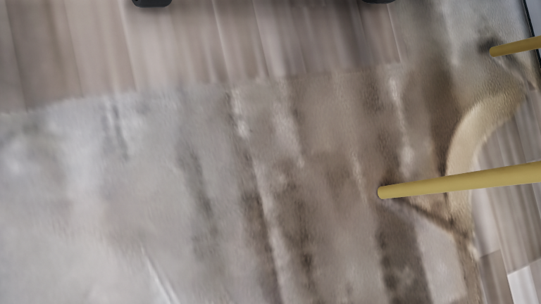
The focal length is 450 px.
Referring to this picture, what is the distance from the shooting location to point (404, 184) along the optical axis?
80.1 cm

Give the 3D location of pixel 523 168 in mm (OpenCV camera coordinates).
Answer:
(353, 23, 633)

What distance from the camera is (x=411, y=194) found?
0.791 meters

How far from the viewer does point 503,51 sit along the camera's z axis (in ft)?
3.317

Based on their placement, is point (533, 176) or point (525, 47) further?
point (525, 47)

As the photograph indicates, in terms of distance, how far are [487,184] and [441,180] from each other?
0.254 feet

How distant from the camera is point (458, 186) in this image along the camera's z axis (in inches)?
28.11

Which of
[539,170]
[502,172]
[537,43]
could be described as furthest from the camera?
[537,43]

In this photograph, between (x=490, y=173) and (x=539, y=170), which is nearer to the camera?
(x=539, y=170)

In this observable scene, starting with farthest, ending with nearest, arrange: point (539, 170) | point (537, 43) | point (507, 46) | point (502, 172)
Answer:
point (507, 46)
point (537, 43)
point (502, 172)
point (539, 170)

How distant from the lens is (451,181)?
0.723m

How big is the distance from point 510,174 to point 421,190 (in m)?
0.154

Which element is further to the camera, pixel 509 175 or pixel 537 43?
pixel 537 43

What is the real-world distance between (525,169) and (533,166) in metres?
0.012

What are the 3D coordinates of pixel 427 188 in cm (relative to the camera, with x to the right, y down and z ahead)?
(26.4, 6.2, 75.9)

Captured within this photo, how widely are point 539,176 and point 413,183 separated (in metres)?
0.209

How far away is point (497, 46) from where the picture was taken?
1.030 meters

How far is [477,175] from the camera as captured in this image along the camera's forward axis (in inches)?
27.05

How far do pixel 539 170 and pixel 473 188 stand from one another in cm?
10.4

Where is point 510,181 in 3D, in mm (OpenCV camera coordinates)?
(344, 42, 649)

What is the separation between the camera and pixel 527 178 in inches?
24.76

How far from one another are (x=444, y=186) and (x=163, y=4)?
20.46 inches

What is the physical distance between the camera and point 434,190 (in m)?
0.750
